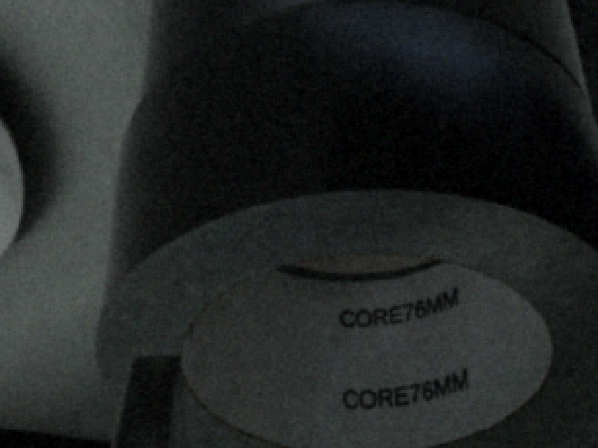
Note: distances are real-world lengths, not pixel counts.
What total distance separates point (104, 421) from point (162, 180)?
262 millimetres

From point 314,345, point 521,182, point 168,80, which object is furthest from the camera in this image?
point 314,345

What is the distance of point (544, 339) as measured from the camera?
0.815ft

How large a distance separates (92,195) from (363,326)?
4.18 inches

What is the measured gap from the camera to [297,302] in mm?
298

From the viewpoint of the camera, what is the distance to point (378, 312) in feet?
0.98

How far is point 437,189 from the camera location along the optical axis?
20.1 cm

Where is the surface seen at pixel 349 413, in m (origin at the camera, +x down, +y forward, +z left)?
(0.046, 0.280, -0.012)

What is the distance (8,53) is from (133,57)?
34 mm

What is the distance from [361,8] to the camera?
230mm

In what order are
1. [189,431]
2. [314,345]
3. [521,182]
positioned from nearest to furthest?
[521,182], [189,431], [314,345]

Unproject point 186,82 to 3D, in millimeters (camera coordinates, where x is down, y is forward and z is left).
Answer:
(-29, 236, 23)

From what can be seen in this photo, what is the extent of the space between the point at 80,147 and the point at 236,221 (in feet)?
0.47

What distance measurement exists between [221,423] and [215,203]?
0.07 metres

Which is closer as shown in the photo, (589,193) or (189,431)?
(589,193)

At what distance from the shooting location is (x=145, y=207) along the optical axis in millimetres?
225

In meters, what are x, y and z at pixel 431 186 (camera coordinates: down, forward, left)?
(-0.007, 0.201, -0.023)

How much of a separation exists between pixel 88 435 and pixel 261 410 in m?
0.22

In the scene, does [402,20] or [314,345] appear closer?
[402,20]

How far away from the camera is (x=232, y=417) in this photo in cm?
26.4

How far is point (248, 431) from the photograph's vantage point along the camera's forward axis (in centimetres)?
26.6

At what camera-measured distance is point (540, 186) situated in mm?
212
